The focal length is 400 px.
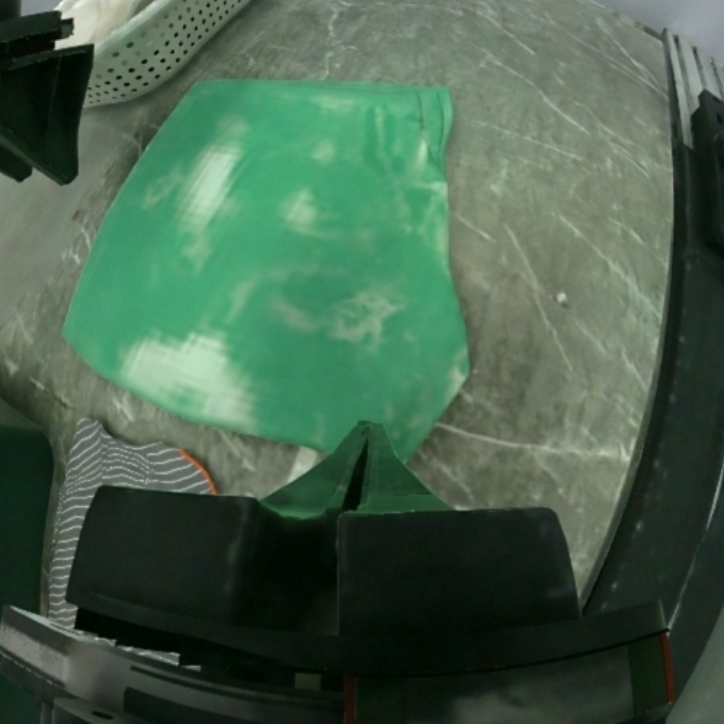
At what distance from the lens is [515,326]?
204 millimetres

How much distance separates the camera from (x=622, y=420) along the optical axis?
0.623ft

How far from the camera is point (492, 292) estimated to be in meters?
0.209

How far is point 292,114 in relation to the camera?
0.769ft

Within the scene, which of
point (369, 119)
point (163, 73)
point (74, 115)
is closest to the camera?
point (74, 115)

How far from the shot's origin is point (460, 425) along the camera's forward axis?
196 mm

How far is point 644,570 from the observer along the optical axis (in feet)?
0.553

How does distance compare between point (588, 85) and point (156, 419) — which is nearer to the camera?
point (156, 419)

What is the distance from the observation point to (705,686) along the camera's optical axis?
14.1 cm

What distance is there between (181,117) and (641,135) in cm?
36.5

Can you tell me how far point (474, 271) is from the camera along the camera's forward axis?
0.212m

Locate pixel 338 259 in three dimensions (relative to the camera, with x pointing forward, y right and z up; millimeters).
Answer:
(209, -13, 55)

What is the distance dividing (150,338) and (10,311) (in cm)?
16.9

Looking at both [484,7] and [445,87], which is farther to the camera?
[484,7]

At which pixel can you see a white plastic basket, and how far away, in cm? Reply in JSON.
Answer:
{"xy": [115, 64], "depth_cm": 20.7}

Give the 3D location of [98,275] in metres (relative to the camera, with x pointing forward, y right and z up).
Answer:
(0.220, -0.176, 0.060)

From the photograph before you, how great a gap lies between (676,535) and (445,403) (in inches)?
6.87

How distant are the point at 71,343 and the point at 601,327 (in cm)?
33.0
